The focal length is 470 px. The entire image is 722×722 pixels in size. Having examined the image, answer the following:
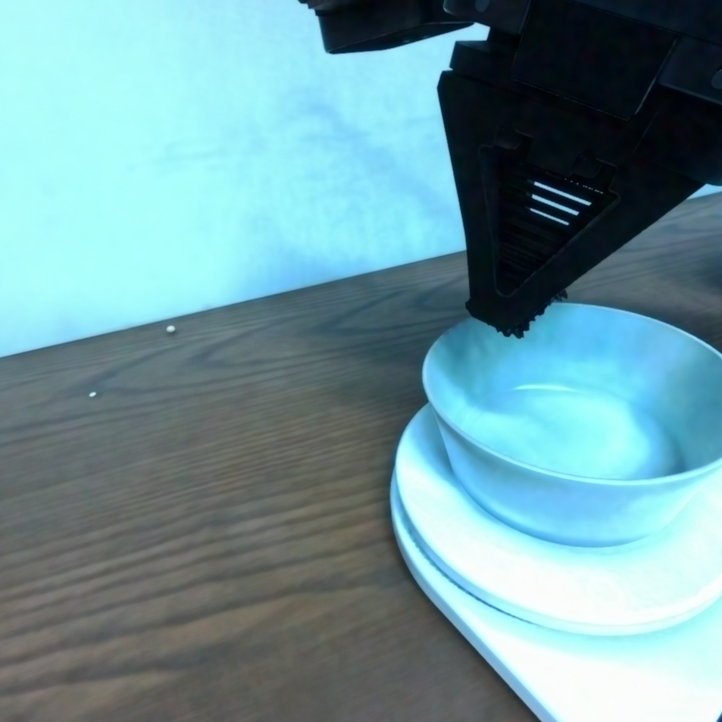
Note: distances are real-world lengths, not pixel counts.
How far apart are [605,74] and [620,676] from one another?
0.567ft

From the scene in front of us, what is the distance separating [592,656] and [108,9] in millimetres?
486

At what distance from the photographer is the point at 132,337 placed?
17.60 inches

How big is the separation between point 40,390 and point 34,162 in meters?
0.183

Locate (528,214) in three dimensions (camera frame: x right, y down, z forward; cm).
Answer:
(5.1, -4.5, 14.2)

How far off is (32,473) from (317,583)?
209mm

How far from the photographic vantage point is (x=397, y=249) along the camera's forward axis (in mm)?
520

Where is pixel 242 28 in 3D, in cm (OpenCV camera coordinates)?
(-9.6, -27.0, 37.9)

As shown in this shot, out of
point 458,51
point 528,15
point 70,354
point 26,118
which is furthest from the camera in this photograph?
point 70,354

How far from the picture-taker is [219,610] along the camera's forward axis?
0.210 meters

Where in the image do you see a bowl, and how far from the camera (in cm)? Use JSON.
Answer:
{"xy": [599, 417], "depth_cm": 22.5}

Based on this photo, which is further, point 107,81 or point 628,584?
point 107,81

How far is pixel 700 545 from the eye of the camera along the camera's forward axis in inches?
6.62

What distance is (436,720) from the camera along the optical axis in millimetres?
166

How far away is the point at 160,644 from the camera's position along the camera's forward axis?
7.89 inches

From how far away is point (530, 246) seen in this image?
147 mm

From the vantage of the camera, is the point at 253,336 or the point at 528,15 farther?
the point at 253,336

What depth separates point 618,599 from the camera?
0.156 meters
